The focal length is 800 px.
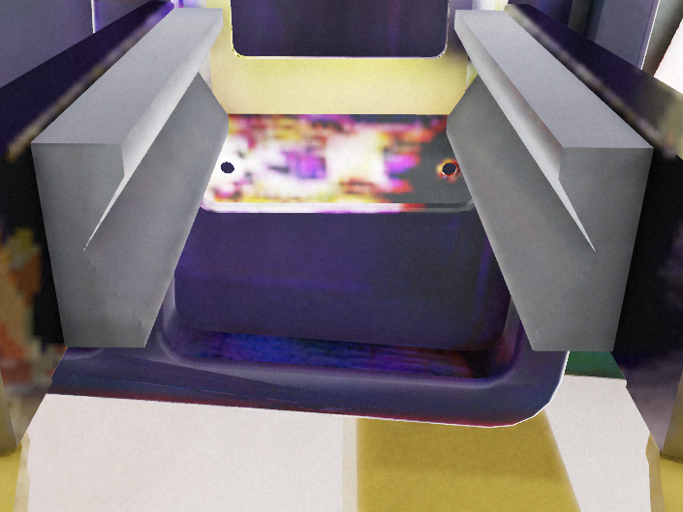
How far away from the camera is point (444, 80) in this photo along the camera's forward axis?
0.13m

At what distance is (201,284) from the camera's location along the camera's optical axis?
180 millimetres

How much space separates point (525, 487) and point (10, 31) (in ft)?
1.63

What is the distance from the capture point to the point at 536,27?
109 millimetres

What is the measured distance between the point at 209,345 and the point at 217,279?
1.5 centimetres

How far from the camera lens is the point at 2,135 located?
6.5cm

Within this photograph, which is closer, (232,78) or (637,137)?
(637,137)

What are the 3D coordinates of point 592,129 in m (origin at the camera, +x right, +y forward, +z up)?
(0.022, 0.071, 0.011)

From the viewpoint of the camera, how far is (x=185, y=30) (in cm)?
10.9

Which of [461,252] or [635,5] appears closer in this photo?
[635,5]

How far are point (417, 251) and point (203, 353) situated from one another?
0.05 meters

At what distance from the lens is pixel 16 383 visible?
0.06m

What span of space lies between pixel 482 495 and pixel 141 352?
0.43 meters

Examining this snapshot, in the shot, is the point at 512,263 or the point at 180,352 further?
the point at 180,352

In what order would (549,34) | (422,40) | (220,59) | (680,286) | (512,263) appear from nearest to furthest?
(680,286) → (512,263) → (549,34) → (220,59) → (422,40)

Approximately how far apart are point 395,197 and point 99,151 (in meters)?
0.08

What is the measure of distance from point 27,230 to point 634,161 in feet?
0.17

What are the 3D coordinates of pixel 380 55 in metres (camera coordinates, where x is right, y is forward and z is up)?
(0.008, 0.157, 0.039)

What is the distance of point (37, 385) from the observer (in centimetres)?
6.8

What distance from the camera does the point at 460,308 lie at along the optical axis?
182 millimetres

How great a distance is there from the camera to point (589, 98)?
0.264 feet

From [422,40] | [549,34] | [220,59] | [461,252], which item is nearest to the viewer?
[549,34]

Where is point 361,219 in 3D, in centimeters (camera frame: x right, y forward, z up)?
(0.4, 17.3, 0.8)
